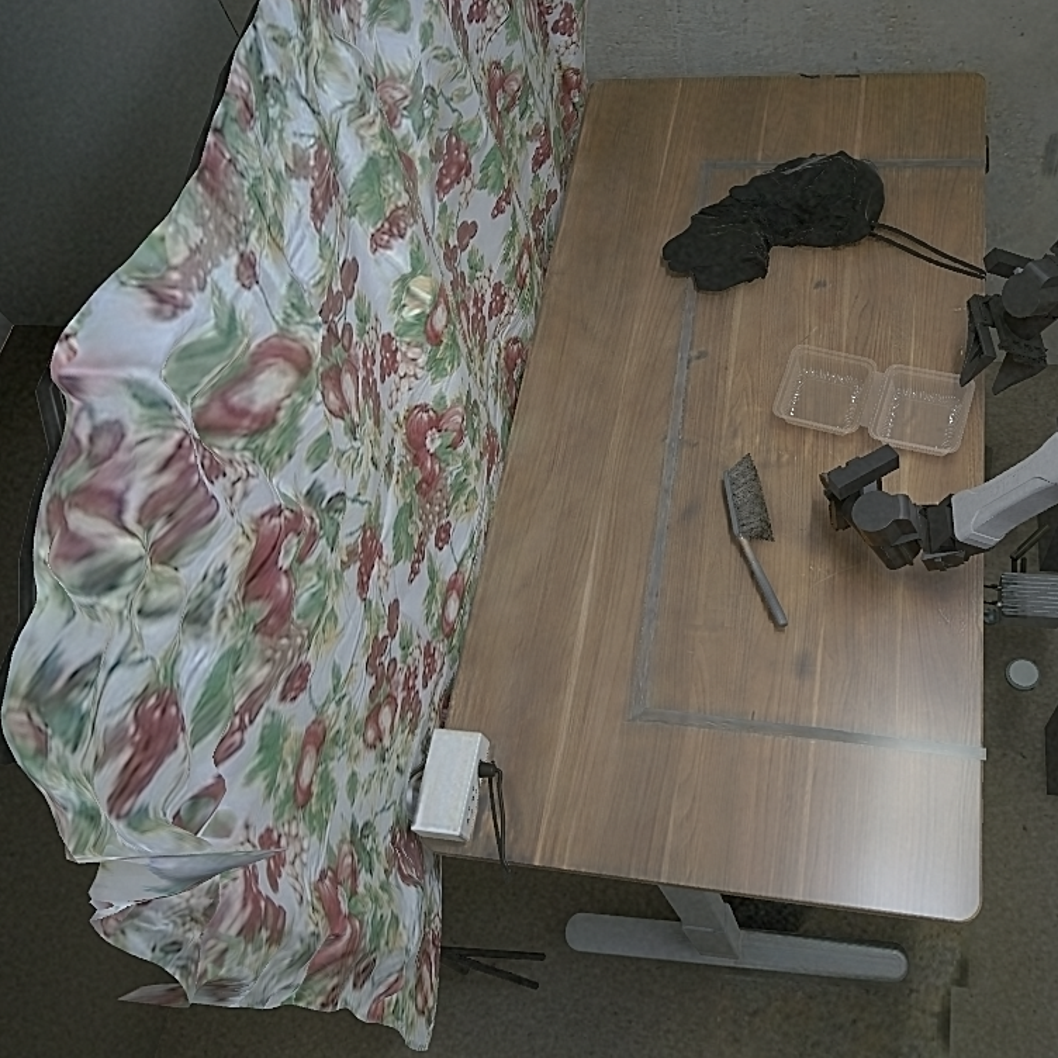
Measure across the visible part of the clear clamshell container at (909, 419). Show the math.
Actual size ~ 28.2 cm
Opposite edges: (780, 382), (966, 418)
Size in the image = sqrt((966 - 780)**2 + (418 - 382)**2) = 189 px
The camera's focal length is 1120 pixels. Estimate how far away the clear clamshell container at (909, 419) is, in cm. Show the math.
Distance from the camera = focal length * actual size / size in the image = 1120 * 28.2 / 189 = 167.1 cm
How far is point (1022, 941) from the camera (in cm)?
214.6
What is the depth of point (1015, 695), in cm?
237.0
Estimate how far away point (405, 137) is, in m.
1.42
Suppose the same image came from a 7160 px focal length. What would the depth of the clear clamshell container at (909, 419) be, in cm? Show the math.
Distance from the camera = focal length * actual size / size in the image = 7160 * 28.2 / 189 = 1068.3 cm
